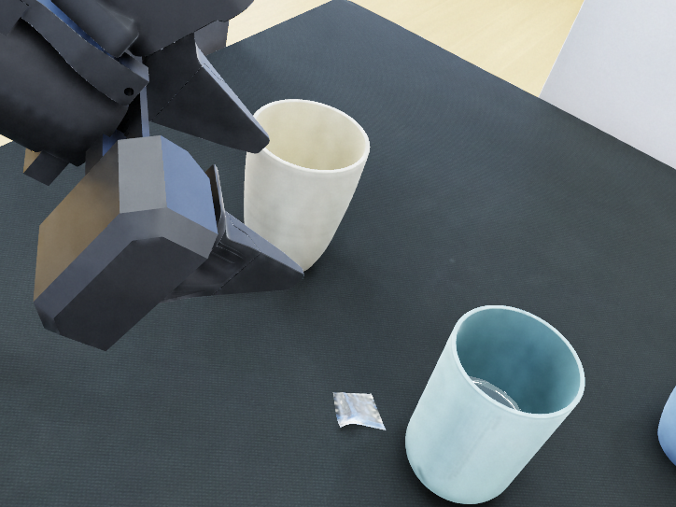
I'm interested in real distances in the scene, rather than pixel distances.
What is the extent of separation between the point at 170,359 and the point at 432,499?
17.8cm

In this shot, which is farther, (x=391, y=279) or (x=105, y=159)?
(x=391, y=279)

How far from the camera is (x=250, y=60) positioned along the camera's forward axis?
72.4 centimetres

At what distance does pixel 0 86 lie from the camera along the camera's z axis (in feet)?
0.755

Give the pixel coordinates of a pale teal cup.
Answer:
(500, 350)

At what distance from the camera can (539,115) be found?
775 mm

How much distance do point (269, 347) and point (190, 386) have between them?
5.9cm

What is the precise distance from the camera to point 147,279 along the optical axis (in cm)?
21.4

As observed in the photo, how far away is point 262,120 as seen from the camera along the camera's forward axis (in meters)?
0.484

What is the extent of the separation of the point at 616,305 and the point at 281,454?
0.309 meters

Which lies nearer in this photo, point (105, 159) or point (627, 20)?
point (105, 159)

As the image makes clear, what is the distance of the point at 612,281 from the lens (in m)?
0.604

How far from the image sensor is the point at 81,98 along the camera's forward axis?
0.242 meters

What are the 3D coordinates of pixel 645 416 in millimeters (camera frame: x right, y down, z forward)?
(212, 113, 506)

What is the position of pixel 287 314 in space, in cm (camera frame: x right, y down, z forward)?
(-3.5, 4.1, 49.9)

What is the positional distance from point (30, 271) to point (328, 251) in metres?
0.208

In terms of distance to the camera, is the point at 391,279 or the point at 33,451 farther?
the point at 391,279

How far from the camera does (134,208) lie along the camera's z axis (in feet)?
0.664
